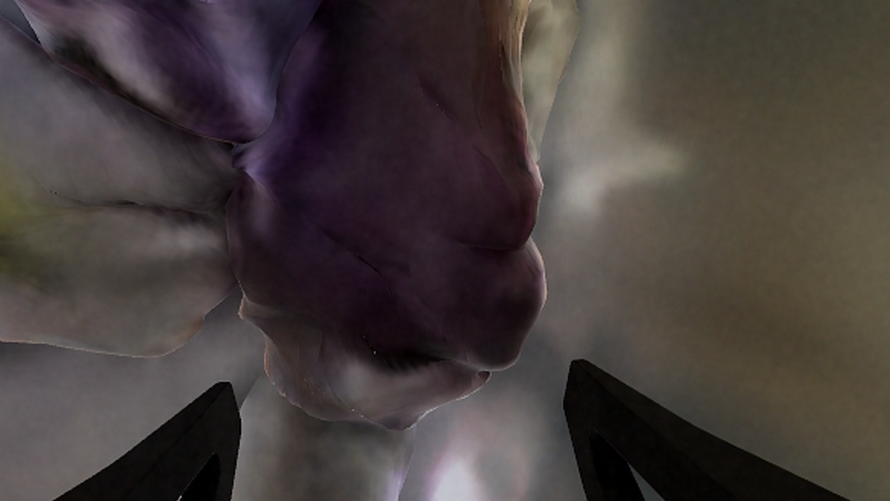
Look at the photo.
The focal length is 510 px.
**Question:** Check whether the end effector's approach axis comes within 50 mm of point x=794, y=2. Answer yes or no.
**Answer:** No.

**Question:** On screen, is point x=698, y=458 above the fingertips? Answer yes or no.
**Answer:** No.

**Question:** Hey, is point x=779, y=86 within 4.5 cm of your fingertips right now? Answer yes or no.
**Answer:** No.

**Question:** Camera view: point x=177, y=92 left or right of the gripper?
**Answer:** left

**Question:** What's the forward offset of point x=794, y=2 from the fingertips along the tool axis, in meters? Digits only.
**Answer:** 0.014

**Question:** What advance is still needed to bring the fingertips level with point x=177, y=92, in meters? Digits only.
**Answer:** 0.006

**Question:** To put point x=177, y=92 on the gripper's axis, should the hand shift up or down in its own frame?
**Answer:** up

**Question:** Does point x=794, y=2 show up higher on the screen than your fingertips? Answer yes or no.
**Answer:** Yes.

